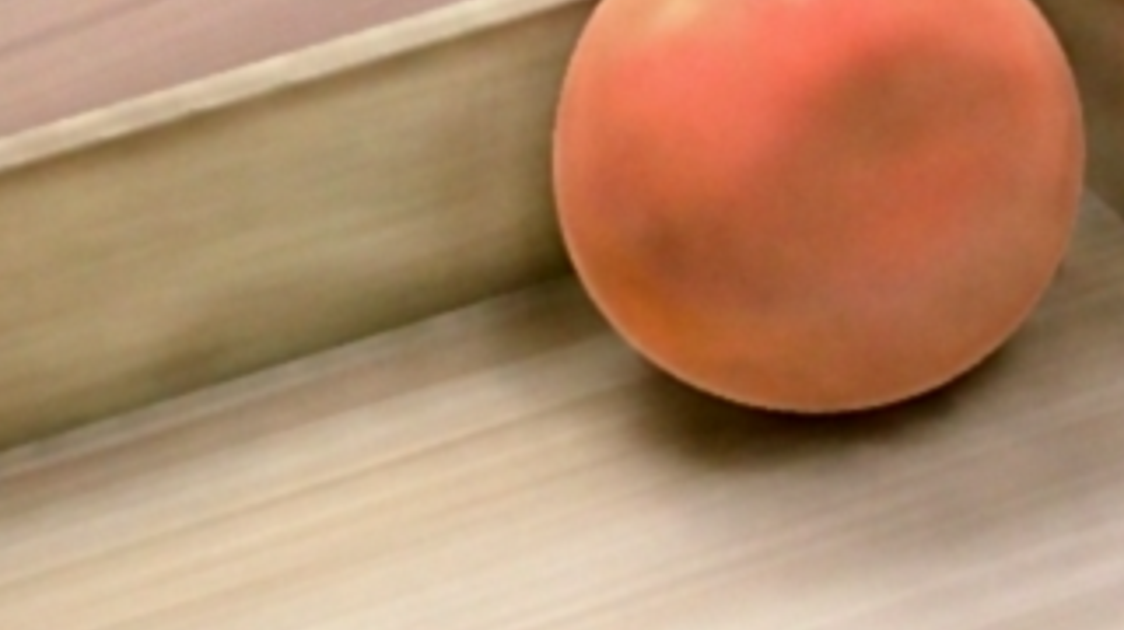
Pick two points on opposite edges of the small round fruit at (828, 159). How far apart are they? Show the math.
Physical size: about 5.0 cm
Edge pixels: (554, 159), (1085, 159)
Size in the image = 1085 - 554 = 531 px
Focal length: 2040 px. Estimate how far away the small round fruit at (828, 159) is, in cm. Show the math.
Distance from the camera = focal length * physical size / size in the image = 2040 * 5.0 / 531 = 19.2 cm
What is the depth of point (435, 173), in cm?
22.6
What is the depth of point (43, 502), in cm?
21.8
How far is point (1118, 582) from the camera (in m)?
0.17
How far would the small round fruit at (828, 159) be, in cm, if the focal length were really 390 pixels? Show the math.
Distance from the camera = focal length * physical size / size in the image = 390 * 5.0 / 531 = 3.7 cm
